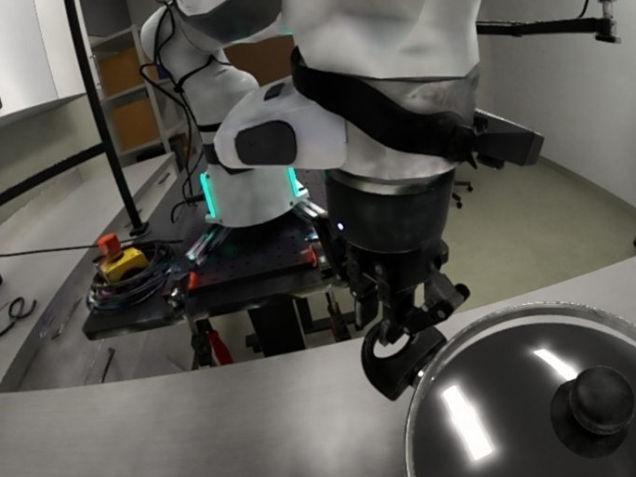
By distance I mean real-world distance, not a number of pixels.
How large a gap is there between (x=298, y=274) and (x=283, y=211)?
4.68 inches

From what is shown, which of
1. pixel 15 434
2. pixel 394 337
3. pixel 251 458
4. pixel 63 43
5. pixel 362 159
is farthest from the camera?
pixel 63 43

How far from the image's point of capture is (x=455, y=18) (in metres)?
0.116

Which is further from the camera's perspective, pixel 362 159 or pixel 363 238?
pixel 363 238

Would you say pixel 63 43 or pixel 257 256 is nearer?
pixel 257 256

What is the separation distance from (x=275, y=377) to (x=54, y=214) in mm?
1559

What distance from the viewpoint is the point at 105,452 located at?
1.061ft

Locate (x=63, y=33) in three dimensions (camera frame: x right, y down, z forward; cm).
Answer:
(-120.4, -103.2, 124.9)

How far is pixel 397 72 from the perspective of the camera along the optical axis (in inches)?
4.93

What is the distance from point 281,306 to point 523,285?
170.4 centimetres

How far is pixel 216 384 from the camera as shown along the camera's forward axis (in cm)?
40.9

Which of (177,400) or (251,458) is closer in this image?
(251,458)

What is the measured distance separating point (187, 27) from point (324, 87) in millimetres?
424

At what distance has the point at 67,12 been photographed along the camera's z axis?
0.538 metres

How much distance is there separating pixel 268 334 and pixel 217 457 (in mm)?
308

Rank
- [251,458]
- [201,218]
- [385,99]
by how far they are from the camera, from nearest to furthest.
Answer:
[385,99], [251,458], [201,218]

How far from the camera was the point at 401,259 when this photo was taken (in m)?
0.216

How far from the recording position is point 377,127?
13.7 cm

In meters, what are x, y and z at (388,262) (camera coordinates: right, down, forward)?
(0.044, 0.015, 0.221)

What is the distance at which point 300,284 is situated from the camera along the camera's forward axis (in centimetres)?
49.7

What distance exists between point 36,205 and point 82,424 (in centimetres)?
151.6

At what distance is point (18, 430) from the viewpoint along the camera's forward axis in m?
0.348

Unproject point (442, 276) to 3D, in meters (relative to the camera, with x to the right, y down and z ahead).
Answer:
(0.076, 0.022, 0.212)
